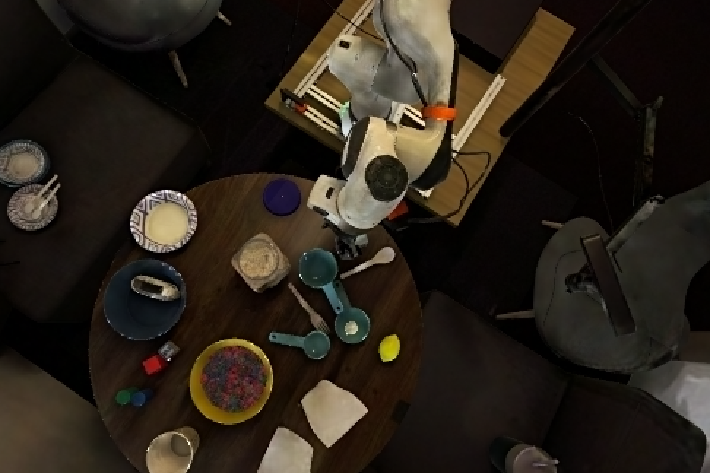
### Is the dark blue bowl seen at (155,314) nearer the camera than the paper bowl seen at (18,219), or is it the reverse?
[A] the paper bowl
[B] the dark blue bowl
[B]

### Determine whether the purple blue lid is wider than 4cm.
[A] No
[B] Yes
[B]

